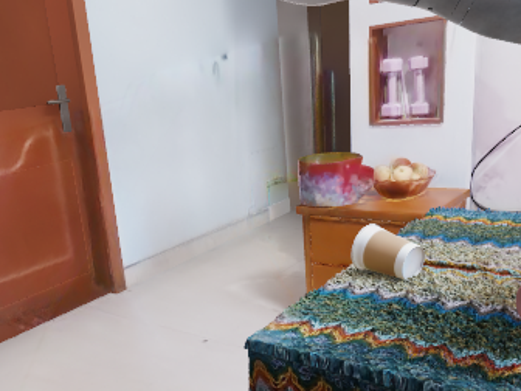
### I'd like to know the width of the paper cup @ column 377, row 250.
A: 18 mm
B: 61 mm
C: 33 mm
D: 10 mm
B: 61 mm

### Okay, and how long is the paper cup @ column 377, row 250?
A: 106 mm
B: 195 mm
A: 106 mm

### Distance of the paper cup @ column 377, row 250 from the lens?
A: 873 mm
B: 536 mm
A: 873 mm

